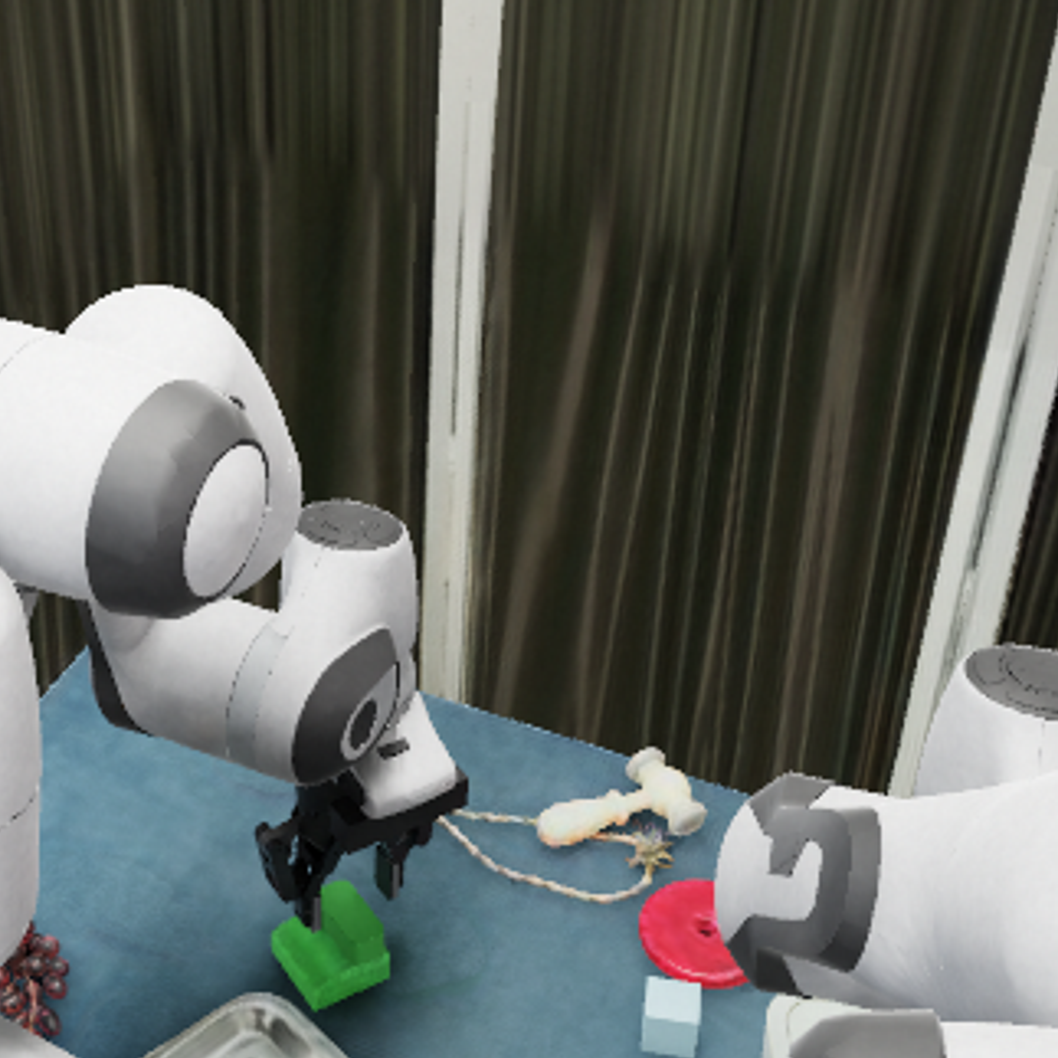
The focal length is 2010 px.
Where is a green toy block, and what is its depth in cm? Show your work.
Pixel: (325, 964)
Edge pixels: (290, 976), (378, 917)
Size in pixels = sqrt((378 - 290)**2 + (976 - 917)**2) = 106 px
Real size ~ 7.7 cm
Distance = focal length * real size / size in pixels = 2010 * 7.7 / 106 = 146.0 cm
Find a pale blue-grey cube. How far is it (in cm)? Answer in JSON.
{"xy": [666, 997], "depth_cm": 138.4}
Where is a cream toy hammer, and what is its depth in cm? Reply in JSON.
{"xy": [565, 817], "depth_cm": 153.8}
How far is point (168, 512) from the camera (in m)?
0.811
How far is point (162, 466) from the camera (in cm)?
81.2
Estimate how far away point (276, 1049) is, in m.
1.403
